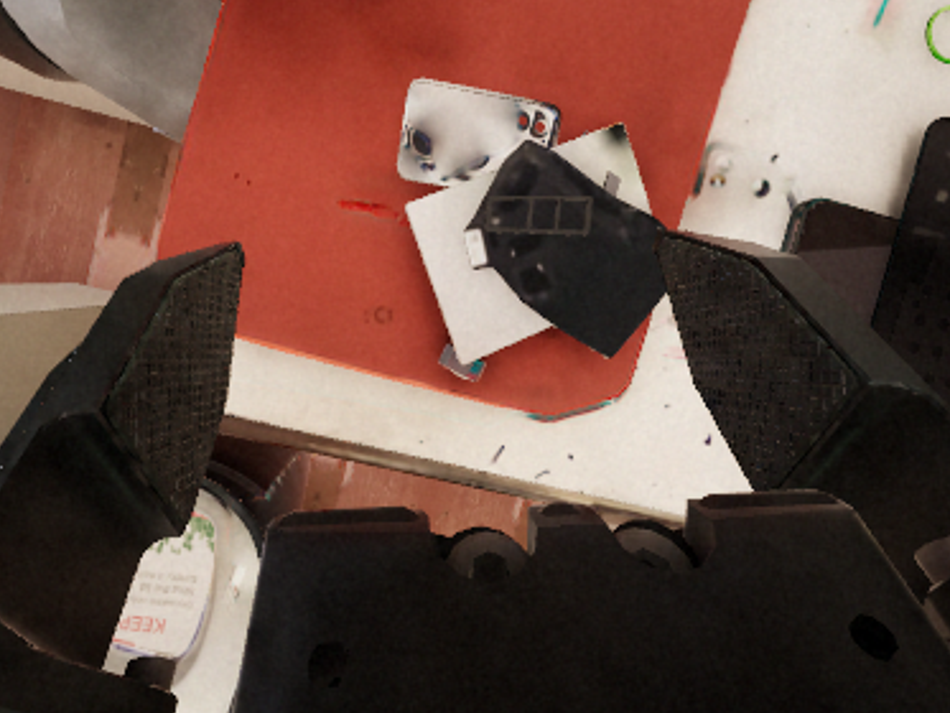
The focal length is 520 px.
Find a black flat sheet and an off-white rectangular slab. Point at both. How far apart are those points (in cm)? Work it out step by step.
Black flat sheet: at (569, 286), depth ≈ 19.3 cm
Off-white rectangular slab: at (475, 306), depth ≈ 19.5 cm
Offset in the image plane ≈ 3.6 cm
Depth offset = 19.5 - 19.3 = 0.2 cm
Total distance = sqrt(offset in the image plane^2 + depth offset^2) = sqrt(3.6^2 + 0.2^2) = 3.6 cm
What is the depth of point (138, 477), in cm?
6.5
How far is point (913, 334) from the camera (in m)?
0.225
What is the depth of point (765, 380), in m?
0.075
